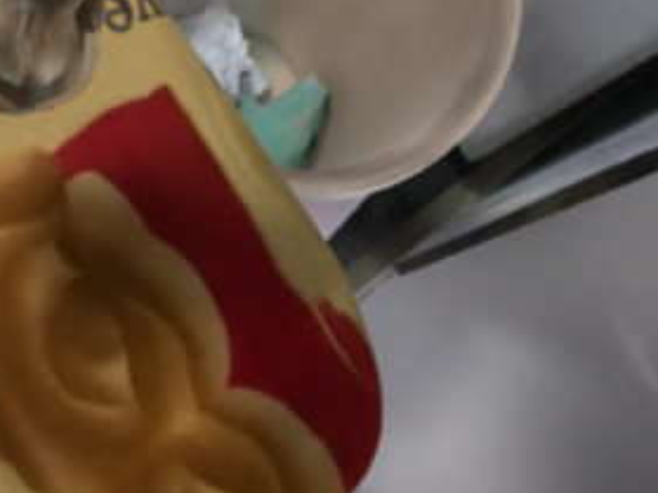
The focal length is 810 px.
Depth of the spot at pixel x=505, y=97 from the viewer?
841 mm
For the spot at pixel x=267, y=314 and the spot at pixel x=428, y=145, whose distance to the camera is larger?
The spot at pixel x=428, y=145
Is the camera more than 200 mm away from the spot at pixel x=312, y=470?
Yep
